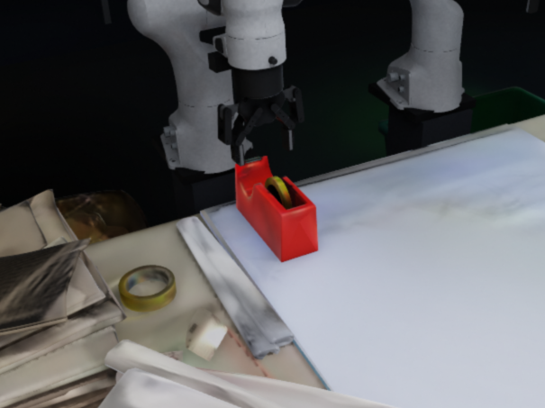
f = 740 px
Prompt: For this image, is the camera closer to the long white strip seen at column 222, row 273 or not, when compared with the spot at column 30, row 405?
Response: nope

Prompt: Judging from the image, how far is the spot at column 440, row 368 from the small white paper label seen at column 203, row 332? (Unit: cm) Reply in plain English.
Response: Measured point to point, the spot at column 440, row 368 and the small white paper label seen at column 203, row 332 are 34.8 cm apart.

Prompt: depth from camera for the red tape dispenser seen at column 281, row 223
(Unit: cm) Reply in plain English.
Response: From the lens, the red tape dispenser seen at column 281, row 223 is about 121.5 cm away.

